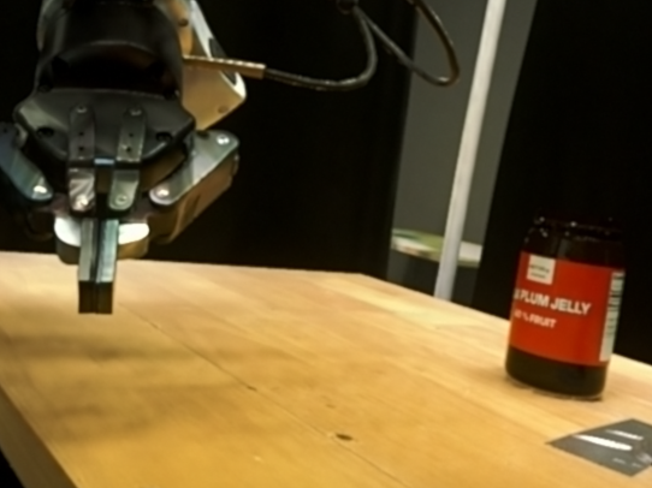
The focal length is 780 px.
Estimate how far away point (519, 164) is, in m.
1.151
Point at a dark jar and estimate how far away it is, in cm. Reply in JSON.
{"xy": [550, 329], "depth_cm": 54.8}
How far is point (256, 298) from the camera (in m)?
0.764
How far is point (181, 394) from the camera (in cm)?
42.9
